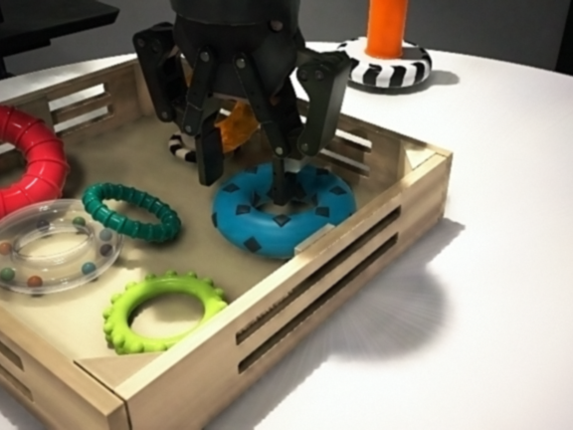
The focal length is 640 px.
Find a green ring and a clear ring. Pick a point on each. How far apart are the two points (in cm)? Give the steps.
Green ring: pixel (168, 214), depth ≈ 43.0 cm
Clear ring: pixel (64, 218), depth ≈ 41.2 cm
Difference in the image plane ≈ 6.3 cm
Depth difference = 43.0 − 41.2 = 1.8 cm
Total distance = √(difference in the image plane² + depth difference²) = √(6.3² + 1.8²) = 6.6 cm
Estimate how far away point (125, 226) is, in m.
0.39
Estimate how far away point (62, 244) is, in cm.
41.5
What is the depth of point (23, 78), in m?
0.65
